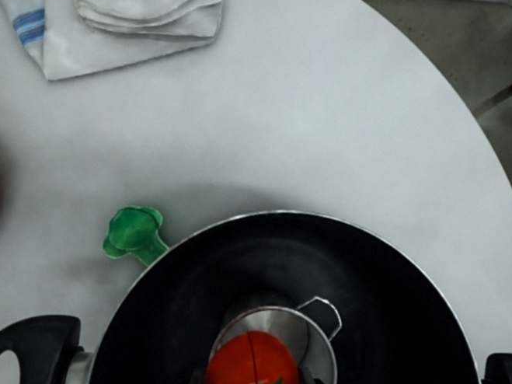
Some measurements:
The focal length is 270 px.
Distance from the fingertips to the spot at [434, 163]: 0.275 m.
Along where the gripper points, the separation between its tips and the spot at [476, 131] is 0.100 m.
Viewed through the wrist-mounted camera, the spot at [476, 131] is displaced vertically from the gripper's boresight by 0.198 m up.
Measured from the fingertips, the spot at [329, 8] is 0.362 m away.
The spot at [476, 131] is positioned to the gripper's right.
